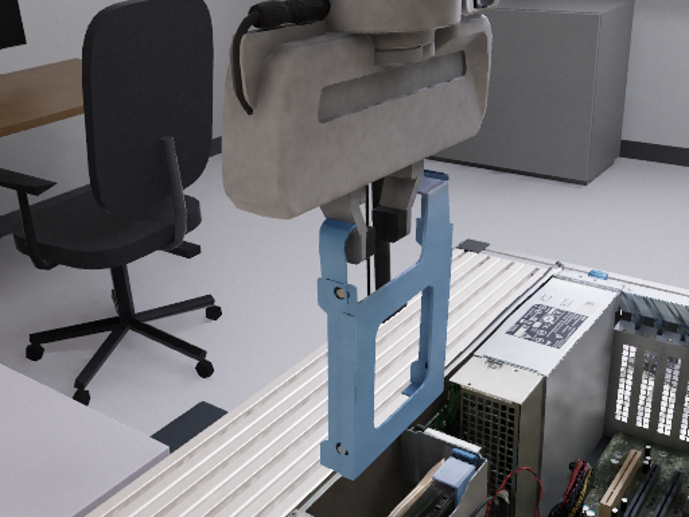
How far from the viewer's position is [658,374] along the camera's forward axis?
754 millimetres

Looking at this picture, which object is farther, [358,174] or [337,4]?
[358,174]

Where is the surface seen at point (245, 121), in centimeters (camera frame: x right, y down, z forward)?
(-4.2, -5.8, 34.7)

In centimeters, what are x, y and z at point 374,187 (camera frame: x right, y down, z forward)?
(3.8, -8.9, 101.8)

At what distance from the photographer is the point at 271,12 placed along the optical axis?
1.104 feet

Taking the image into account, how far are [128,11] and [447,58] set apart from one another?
1.69m

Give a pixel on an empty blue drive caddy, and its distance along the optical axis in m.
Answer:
(349, 405), 0.452 m

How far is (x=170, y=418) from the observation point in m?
2.30

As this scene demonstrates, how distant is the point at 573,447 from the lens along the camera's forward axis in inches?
29.14

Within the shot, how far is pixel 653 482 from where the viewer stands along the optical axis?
72.1 centimetres

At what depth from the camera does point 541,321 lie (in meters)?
0.71

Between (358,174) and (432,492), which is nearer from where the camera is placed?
(358,174)

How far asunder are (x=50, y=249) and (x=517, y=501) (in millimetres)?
1886

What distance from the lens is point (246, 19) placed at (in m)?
0.33

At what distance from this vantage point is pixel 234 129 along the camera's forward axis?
35.1cm

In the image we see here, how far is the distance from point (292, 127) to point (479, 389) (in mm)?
345

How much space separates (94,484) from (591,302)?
1.682ft

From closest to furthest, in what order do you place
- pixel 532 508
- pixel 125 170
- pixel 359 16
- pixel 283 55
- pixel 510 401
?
pixel 283 55 < pixel 359 16 < pixel 510 401 < pixel 532 508 < pixel 125 170
